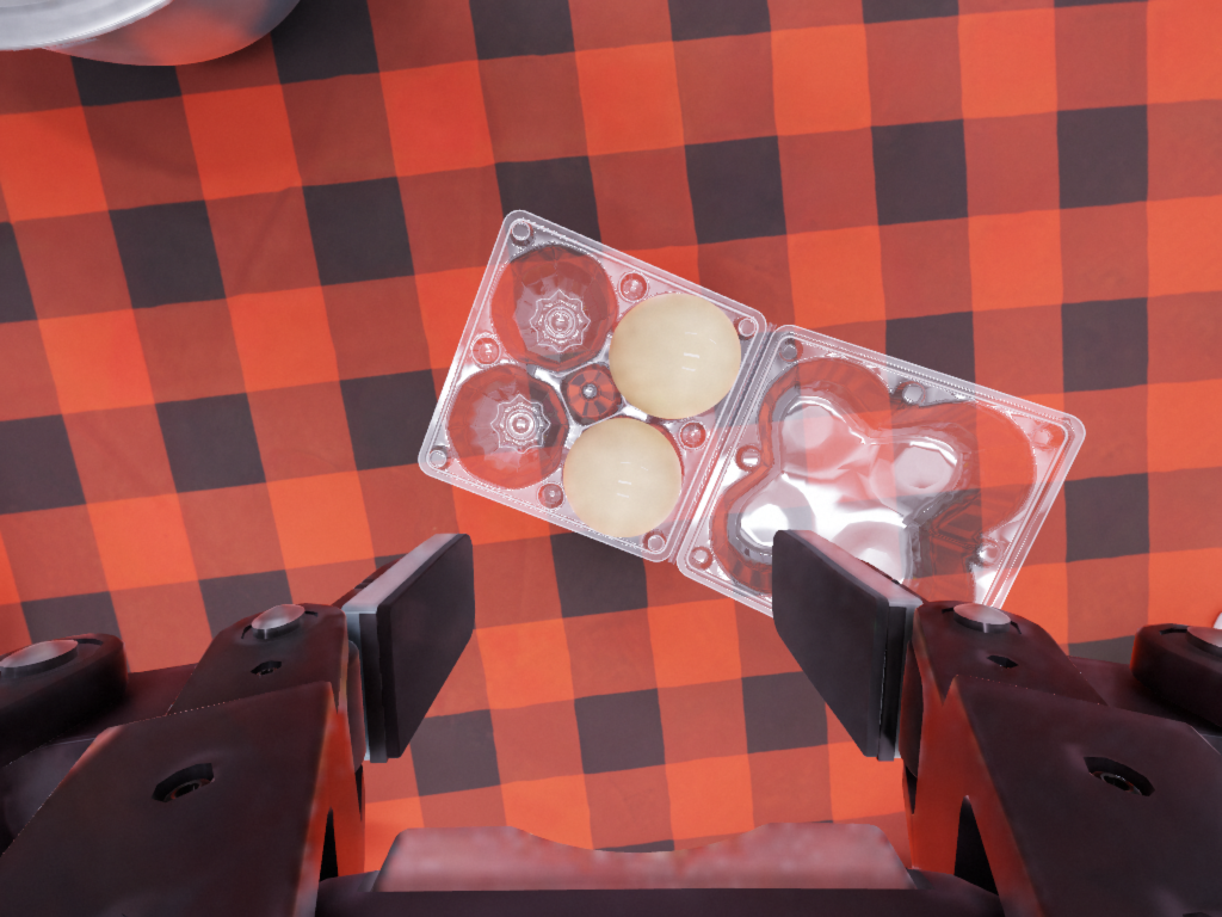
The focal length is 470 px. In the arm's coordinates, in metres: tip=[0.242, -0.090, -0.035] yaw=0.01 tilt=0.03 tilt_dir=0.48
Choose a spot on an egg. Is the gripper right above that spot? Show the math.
Egg: at (616, 494)
Spot straight below the gripper: (613, 519)
Error right in the picture ~ 0.000 m
Error up in the picture ~ 0.010 m
Picture right, in the arm's axes = (cos(yaw), sin(yaw)) = (cos(0.01), sin(0.01)) = (1.000, 0.010)
Picture up, in the arm's axes = (-sin(yaw), cos(yaw)) = (-0.010, 1.000)
Move = error right * picture right + error up * picture up = 0.000 * (1.000, 0.010) + 0.010 * (-0.010, 1.000) = (0.000, 0.010) m
Goal = tip + move = (0.242, -0.090) + (0.000, 0.010) = (0.242, -0.080) m
Length of the move = sqrt(0.000**2 + 0.010**2) = 0.010 m
Lined up (within 0.02 m)? 0.010 < 0.02, so yes
